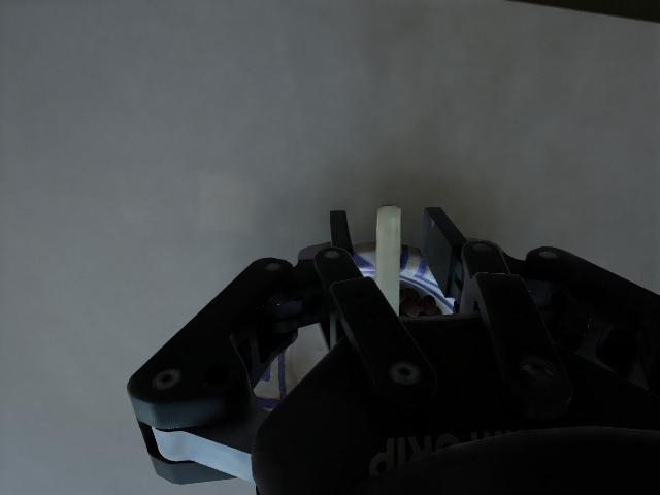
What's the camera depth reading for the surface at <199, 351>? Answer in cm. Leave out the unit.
8.9
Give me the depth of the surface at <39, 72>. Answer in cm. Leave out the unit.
20.1
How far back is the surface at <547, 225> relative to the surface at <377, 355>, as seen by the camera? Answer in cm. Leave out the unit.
14.9
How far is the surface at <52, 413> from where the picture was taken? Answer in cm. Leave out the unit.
25.0
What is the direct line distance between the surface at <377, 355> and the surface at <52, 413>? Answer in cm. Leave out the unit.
26.3
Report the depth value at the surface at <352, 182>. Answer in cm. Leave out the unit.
21.9
